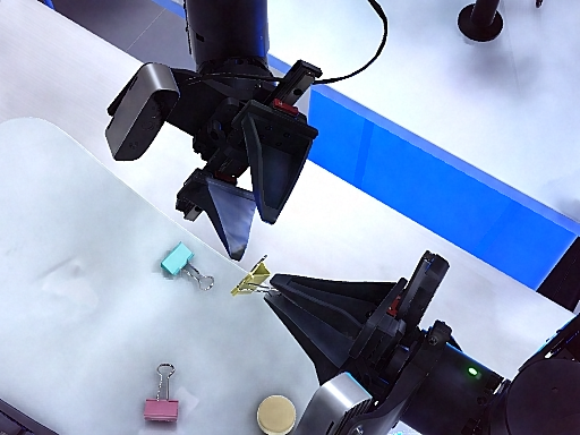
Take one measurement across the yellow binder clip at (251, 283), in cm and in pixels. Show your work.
True span ≈ 2.6 cm
Opposite edges: (231, 291), (268, 277)
Apparent span = sqrt((268 - 231)^2 + (291 - 277)^2) = 40 px
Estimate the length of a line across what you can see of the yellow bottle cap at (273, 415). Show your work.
True span ≈ 3.0 cm
Opposite edges: (257, 415), (295, 415)
Apparent span = 295 - 257 = 38 px
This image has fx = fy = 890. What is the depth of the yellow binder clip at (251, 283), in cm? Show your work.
Depth = focal length * true span / apparent span = 890 * 2.6 / 40 = 57.9 cm
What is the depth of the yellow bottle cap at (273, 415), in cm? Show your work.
Depth = focal length * true span / apparent span = 890 * 3.0 / 38 = 70.3 cm
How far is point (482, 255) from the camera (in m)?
1.307
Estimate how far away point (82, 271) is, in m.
0.754
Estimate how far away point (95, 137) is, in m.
0.885
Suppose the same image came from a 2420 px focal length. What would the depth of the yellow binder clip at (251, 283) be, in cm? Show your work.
Depth = focal length * true span / apparent span = 2420 * 2.6 / 40 = 157.3 cm
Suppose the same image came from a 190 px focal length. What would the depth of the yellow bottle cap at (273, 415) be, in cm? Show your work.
Depth = focal length * true span / apparent span = 190 * 3.0 / 38 = 15.0 cm
